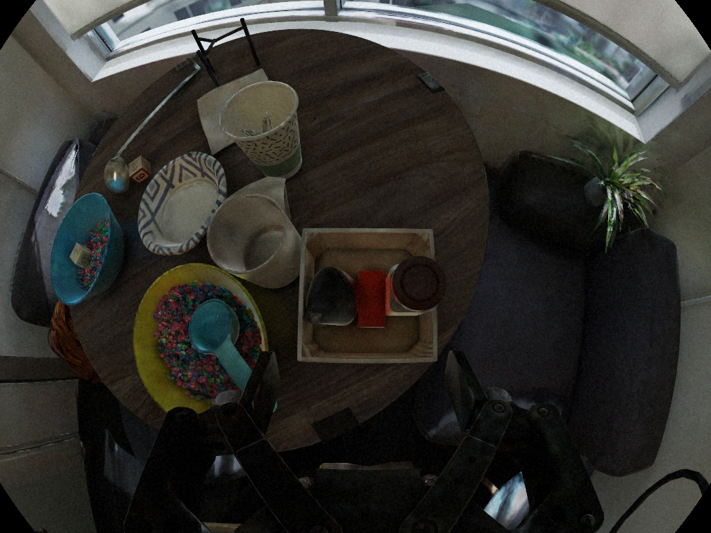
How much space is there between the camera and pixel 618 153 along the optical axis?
734 millimetres

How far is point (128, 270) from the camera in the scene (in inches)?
13.48

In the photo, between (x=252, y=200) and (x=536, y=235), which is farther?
(x=536, y=235)

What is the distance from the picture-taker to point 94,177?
38.7 cm

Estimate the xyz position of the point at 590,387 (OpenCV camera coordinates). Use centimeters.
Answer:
(89.8, 46.3, 76.6)

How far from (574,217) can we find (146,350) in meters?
1.229

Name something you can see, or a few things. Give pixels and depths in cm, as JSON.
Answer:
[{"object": "off-white container", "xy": [267, 230], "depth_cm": 33.9}, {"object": "blue bowl", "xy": [63, 271], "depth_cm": 29.9}, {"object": "utensil", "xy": [223, 318], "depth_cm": 30.5}, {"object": "potted plant", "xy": [611, 183], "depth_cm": 71.8}]

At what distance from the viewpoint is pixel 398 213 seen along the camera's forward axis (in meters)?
0.351

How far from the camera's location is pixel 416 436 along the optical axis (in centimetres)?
119.5

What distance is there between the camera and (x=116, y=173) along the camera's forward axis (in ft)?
1.088

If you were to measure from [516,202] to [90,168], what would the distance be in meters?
1.230

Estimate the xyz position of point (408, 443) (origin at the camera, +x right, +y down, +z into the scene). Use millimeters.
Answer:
(257, 857, 1188)

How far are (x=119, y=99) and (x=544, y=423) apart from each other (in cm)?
181.3

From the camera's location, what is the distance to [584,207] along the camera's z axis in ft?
2.710

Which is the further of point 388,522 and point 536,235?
point 536,235

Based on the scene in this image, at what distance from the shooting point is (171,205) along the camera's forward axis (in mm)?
358

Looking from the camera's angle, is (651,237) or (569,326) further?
(569,326)

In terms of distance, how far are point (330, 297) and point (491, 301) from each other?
33.84 inches
